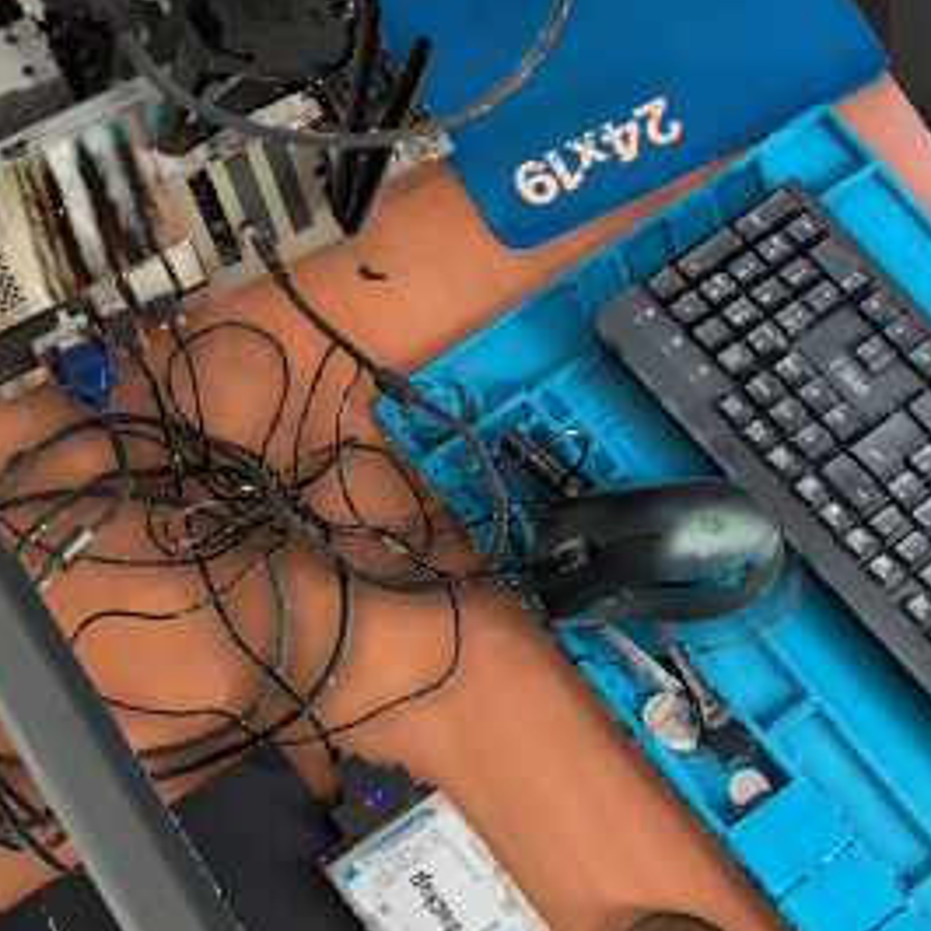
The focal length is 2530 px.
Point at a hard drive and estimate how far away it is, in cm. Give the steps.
Position in the image: (407, 887)
Opposite edges: (353, 911), (468, 823)
Apparent span = √((468 − 353)² + (911 − 823)²) = 145 px
Actual span ≈ 7.0 cm
Distance from the camera = focal length × actual span / apparent span = 2530 × 7.0 / 145 = 122.1 cm
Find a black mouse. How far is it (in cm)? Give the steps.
Position in the image: (628, 530)
Opposite edges: (528, 554), (783, 547)
Apparent span = √((783 − 528)² + (554 − 547)²) = 255 px
Actual span ≈ 12.7 cm
Distance from the camera = focal length × actual span / apparent span = 2530 × 12.7 / 255 = 126.0 cm
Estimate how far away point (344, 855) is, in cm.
122.1
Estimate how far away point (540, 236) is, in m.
1.346
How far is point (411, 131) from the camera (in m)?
1.070
